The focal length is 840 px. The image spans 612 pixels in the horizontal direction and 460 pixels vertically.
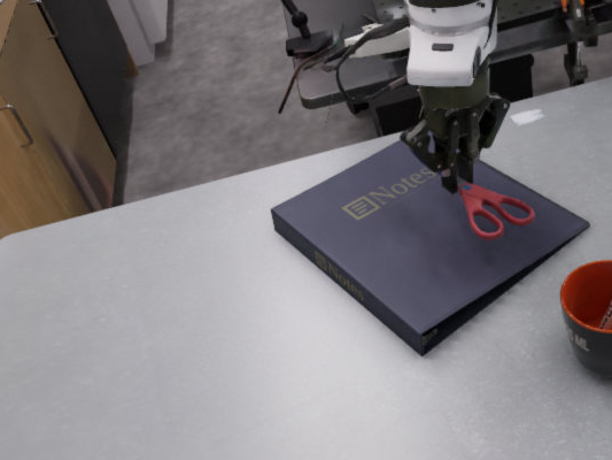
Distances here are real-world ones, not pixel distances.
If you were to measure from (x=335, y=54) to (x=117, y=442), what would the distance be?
0.49m

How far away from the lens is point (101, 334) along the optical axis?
3.451ft

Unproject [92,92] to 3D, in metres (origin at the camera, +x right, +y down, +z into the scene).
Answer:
(-0.608, -0.391, 2.382)

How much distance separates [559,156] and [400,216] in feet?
0.74

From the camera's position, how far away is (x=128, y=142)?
270.8 centimetres

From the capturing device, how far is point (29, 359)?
1.05m

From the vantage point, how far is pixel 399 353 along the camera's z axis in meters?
0.92

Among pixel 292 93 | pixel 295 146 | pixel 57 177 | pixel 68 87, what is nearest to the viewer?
pixel 57 177

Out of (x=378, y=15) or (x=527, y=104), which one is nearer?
(x=527, y=104)

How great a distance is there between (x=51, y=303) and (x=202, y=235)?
0.725 ft

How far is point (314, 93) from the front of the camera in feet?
3.94

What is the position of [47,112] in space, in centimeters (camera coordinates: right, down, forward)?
(-62.0, -28.3, 200.4)

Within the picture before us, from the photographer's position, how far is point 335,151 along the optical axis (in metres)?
1.20

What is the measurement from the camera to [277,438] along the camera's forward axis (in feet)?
2.90

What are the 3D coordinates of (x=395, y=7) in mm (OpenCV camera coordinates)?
(137, -340, 1291)

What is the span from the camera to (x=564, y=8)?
1.17 m

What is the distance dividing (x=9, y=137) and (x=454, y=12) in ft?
3.95

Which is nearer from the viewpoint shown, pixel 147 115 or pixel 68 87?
pixel 68 87

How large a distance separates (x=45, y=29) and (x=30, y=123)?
37.3cm

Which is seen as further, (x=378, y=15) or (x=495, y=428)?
(x=378, y=15)

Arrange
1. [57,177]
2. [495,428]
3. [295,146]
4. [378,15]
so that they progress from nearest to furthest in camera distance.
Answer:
[495,428]
[378,15]
[57,177]
[295,146]

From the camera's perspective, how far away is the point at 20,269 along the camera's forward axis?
1.18 meters

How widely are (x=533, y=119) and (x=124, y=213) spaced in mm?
588
